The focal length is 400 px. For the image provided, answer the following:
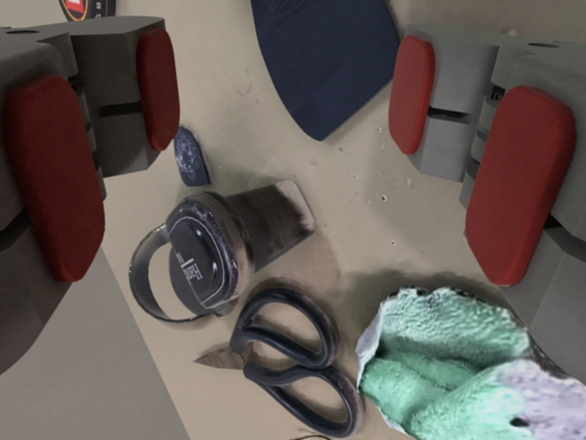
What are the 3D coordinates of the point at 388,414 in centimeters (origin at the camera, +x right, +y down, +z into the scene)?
(4.5, 9.3, 19.3)

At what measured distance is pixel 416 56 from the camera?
0.356 ft

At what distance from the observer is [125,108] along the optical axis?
104mm

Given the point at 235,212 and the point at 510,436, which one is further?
the point at 235,212

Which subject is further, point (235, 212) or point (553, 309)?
point (235, 212)

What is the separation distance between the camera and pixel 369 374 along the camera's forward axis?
0.199 m

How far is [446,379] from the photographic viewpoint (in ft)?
0.549

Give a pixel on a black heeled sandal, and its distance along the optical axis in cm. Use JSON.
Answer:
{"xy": [235, 230], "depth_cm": 18.6}

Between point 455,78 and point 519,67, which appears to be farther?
point 455,78

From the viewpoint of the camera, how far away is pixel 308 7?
0.179 m

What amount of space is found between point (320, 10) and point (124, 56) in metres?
0.109

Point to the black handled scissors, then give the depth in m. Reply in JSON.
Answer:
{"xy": [232, 357], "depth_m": 0.347}

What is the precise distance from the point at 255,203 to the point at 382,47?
0.093m

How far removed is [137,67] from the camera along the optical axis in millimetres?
99

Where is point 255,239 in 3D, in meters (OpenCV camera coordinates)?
(-0.019, 0.010, 0.198)

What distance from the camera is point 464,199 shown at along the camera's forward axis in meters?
0.100

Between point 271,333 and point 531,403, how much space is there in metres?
0.173

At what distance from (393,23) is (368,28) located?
0.011 m

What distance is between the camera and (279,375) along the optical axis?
0.288m
